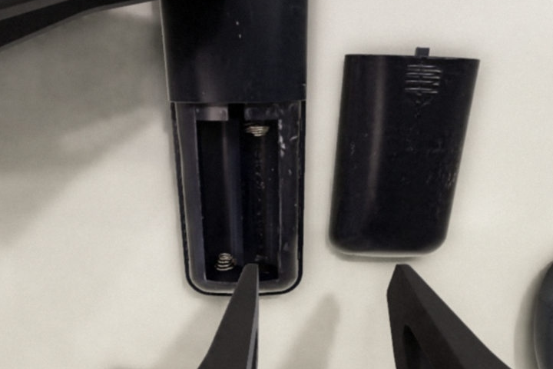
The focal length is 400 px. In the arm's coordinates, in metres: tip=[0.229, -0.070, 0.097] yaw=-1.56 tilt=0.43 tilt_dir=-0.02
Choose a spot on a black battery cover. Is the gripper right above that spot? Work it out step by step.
Black battery cover: pixel (391, 188)
Going straight down, the gripper lands at: (314, 242)
Error right in the image: about 0.020 m
Error up in the image: about 0.022 m
Image right, in the arm's axes = (cos(yaw), sin(yaw)) = (cos(-1.56), sin(-1.56)) = (0.011, -1.000)
Image up, in the arm's axes = (-sin(yaw), cos(yaw)) = (1.000, 0.011)
Move = error right * image right + error up * image up = 0.020 * (0.011, -1.000) + 0.022 * (1.000, 0.011) = (0.022, -0.020) m
Goal = tip + move = (0.229, -0.070) + (0.022, -0.020) = (0.251, -0.090) m
Length of the move = sqrt(0.022^2 + (-0.020)^2) = 0.030 m
Lined up (within 0.02 m)? 0.030 >= 0.02, so no
